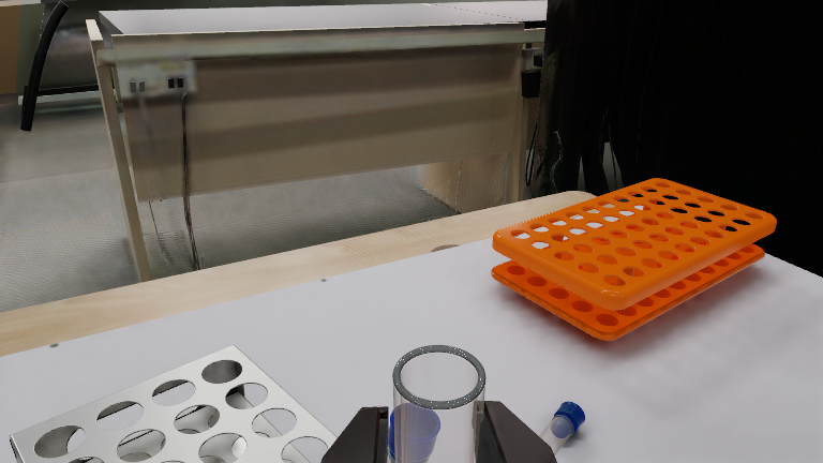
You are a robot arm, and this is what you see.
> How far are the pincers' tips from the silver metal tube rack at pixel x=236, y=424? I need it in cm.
The gap between the jaw tips and the silver metal tube rack at pixel x=236, y=424 is about 17.8 cm.
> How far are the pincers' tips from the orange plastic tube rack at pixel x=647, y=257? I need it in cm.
The gap between the jaw tips and the orange plastic tube rack at pixel x=647, y=257 is about 39.5 cm.
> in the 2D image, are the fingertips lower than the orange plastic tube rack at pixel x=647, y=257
Yes.
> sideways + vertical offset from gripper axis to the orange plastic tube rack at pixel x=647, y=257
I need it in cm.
The sideways and vertical offset from the gripper's axis to the orange plastic tube rack at pixel x=647, y=257 is 17.2 cm right and 16.1 cm down.
